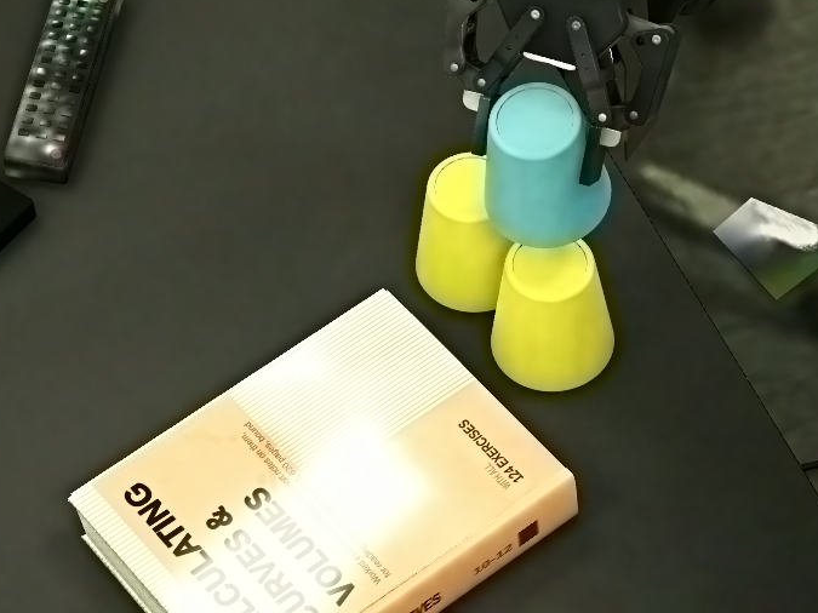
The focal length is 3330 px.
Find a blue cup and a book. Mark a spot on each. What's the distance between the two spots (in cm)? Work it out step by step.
Blue cup: at (559, 215), depth ≈ 199.4 cm
Book: at (347, 473), depth ≈ 200.7 cm
Offset in the image plane ≈ 20.2 cm
Depth offset = 200.7 - 199.4 = 1.3 cm
Total distance = √(offset in the image plane² + depth offset²) = √(20.2² + 1.3²) = 20.2 cm
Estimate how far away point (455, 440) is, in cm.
202.0
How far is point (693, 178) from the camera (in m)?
3.117
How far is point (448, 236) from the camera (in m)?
2.088
